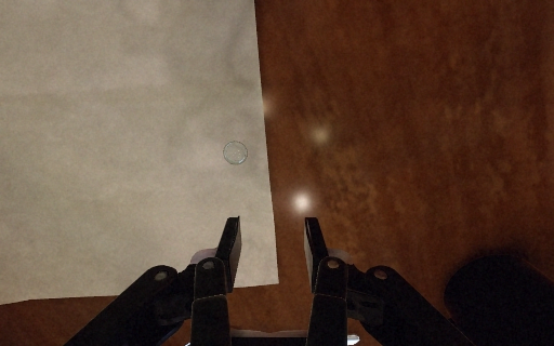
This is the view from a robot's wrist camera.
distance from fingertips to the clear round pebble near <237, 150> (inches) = 2.4
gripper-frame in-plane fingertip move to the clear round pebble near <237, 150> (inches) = left 1.0 / up 1.4
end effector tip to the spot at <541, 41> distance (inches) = 8.3
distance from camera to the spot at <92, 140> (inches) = 7.6
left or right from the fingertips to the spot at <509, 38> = right
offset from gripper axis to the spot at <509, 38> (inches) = right 6.0 / up 4.2
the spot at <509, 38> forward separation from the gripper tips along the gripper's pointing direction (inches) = 2.2
